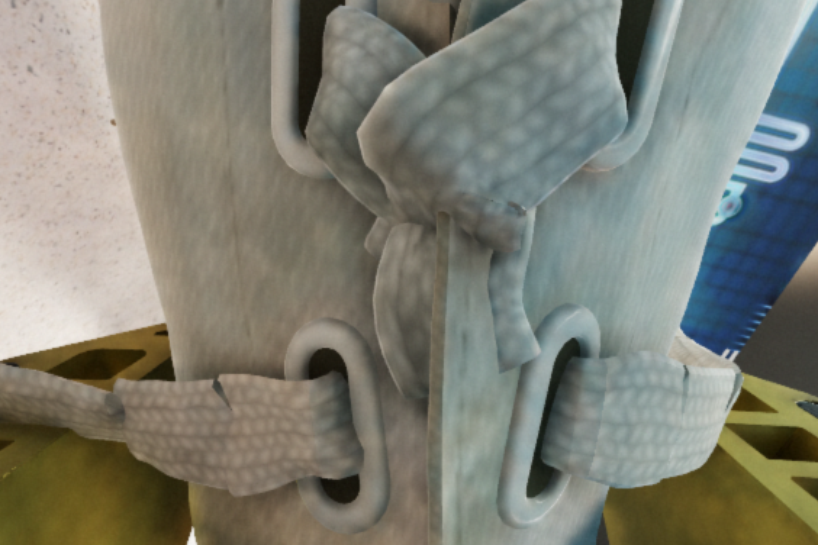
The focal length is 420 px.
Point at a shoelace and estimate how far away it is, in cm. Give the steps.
Pixel: (662, 432)
Opposite edges: (615, 488), (660, 353)
Span in the image = sqrt((660 - 615)^2 + (488 - 353)^2) = 142 px
Physical span: about 1.3 cm
Distance from the camera = focal length * physical span / span in the image = 420 * 1.3 / 142 = 3.8 cm
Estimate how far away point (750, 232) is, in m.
0.746
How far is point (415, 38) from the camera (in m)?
0.035
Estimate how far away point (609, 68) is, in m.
0.030
